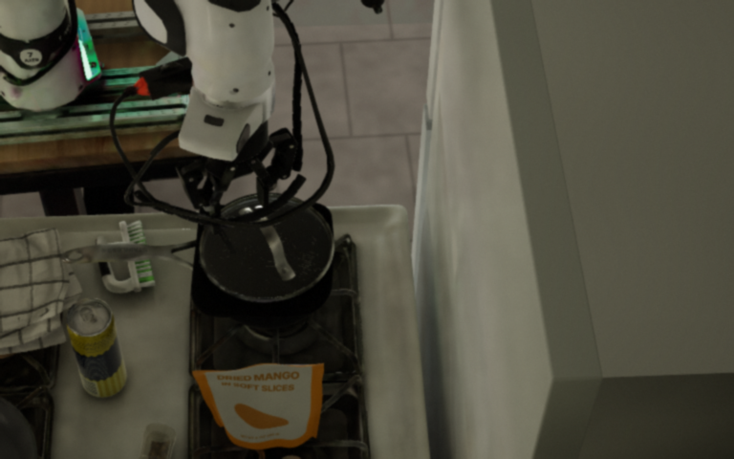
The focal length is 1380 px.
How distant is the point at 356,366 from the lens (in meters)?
1.747

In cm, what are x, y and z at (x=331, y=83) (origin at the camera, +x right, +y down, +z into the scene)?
(-8.6, -34.8, 329.7)

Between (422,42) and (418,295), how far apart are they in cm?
140.1

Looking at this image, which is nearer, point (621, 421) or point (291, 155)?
point (621, 421)

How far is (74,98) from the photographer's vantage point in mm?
2188

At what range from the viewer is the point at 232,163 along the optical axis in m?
1.549

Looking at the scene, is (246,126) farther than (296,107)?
No

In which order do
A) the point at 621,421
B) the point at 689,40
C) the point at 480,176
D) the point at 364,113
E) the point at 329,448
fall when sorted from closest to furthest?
1. the point at 621,421
2. the point at 689,40
3. the point at 480,176
4. the point at 329,448
5. the point at 364,113

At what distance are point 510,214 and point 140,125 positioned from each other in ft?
3.738

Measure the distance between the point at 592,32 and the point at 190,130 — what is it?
0.435 meters

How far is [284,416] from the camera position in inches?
62.59

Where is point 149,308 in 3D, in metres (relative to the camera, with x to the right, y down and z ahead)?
(-0.286, 0.104, 1.813)

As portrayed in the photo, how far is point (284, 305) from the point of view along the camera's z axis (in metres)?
1.670

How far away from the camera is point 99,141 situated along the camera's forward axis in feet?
7.264

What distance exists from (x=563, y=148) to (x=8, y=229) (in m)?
0.965

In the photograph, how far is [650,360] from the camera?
105.3 centimetres

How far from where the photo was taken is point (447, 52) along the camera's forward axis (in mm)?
1619
